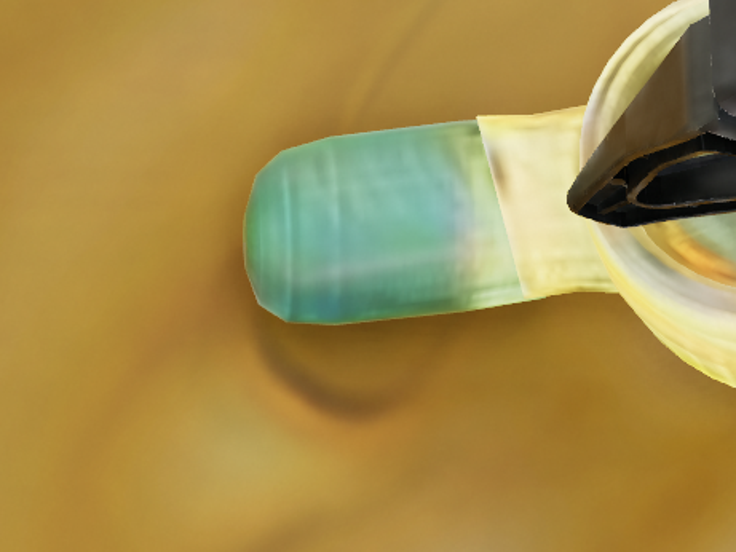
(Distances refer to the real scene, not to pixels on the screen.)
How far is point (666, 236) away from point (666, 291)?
roughly 1.5 cm
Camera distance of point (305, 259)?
77.9 cm, roughly.
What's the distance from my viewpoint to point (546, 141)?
About 77.0 cm.
